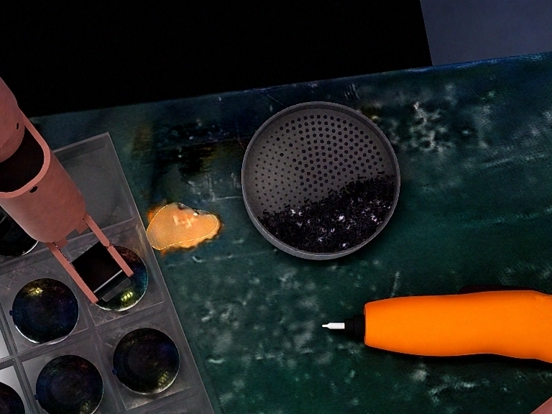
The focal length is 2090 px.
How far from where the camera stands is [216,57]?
1879 millimetres

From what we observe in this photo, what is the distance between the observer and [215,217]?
1.457 metres

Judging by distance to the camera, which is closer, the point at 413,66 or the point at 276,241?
the point at 276,241

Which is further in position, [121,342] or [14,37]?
[14,37]

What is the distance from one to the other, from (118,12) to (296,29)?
24.1cm

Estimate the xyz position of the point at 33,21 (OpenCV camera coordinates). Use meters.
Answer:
(-0.204, -0.156, 1.757)

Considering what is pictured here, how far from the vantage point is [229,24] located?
6.194 ft

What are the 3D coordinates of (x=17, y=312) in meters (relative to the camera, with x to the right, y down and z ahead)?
(-0.175, 0.071, 1.418)

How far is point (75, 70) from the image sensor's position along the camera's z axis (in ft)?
6.000

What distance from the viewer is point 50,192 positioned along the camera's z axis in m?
1.197

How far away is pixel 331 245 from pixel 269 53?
475mm

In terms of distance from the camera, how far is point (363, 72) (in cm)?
188.8

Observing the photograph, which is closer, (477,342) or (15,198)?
(15,198)

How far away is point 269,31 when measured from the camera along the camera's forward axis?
1.890m

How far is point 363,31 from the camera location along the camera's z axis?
1.898 metres

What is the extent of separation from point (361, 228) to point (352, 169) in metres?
0.043

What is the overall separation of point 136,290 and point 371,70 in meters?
0.527
